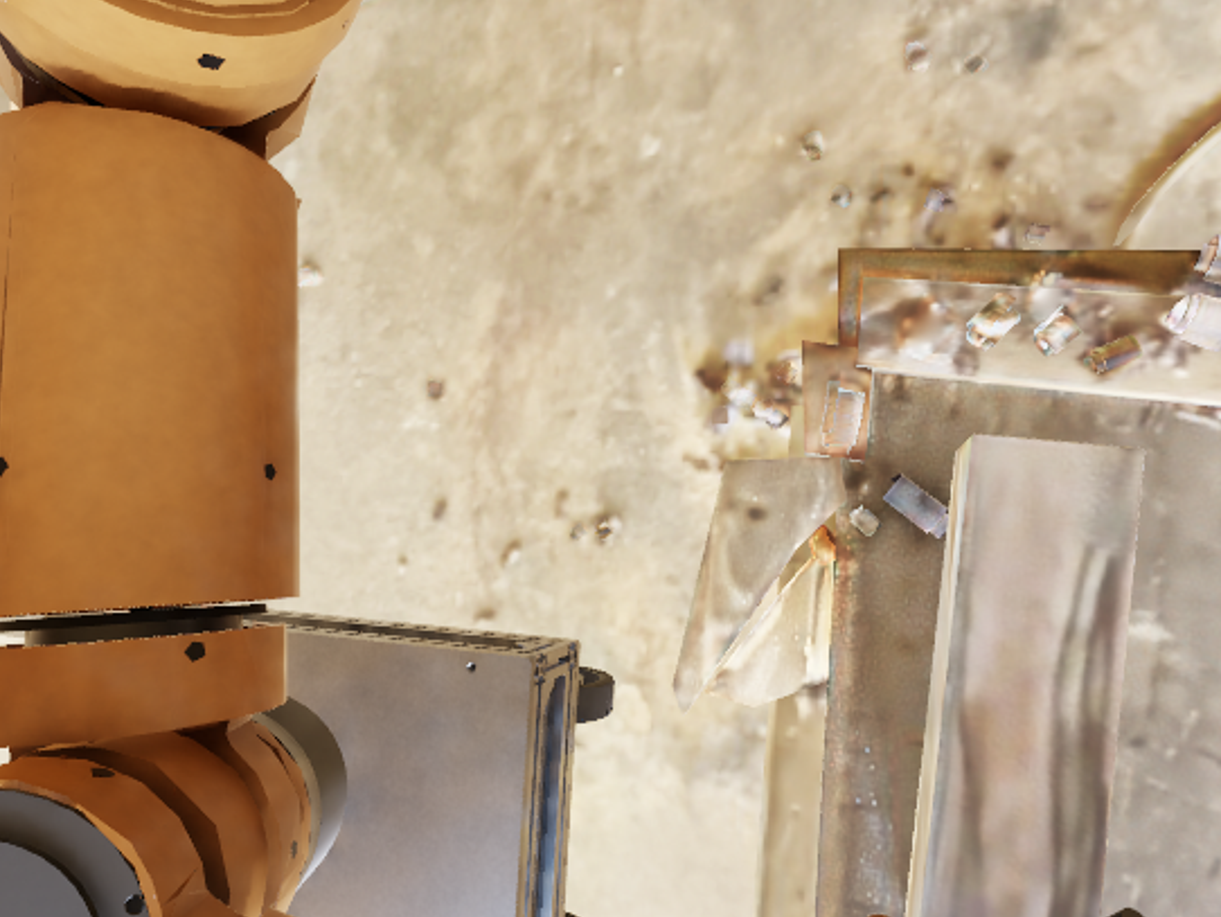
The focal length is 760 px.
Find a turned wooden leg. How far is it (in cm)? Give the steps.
Location: (1017, 870)
Edge pixels: (926, 719), (1116, 738)
Apparent span = √((1116 - 926)² + (738 - 719)²) = 191 px
Physical span ≈ 6.8 cm
Depth = focal length · physical span / apparent span = 760 · 6.8 / 191 = 27.1 cm
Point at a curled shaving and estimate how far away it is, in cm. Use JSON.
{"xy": [987, 327], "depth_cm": 33.0}
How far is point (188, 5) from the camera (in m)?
0.183
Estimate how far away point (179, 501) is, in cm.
19.5
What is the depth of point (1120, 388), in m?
0.330
